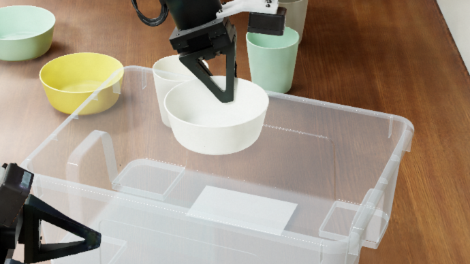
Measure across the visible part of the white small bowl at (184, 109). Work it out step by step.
Real size: about 10.7 cm
Opposite edges: (168, 117), (264, 115)
Size in the image = sqrt((264 - 168)^2 + (117 - 115)^2) = 96 px
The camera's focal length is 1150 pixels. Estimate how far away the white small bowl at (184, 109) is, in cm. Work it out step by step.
Distance from the camera = focal length * real size / size in the image = 1150 * 10.7 / 96 = 128.2 cm
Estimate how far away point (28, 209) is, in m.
1.087
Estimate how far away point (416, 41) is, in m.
1.829
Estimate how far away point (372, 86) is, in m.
1.705
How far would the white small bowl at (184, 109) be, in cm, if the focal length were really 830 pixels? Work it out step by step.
Distance from the camera = focal length * real size / size in the image = 830 * 10.7 / 96 = 92.5 cm
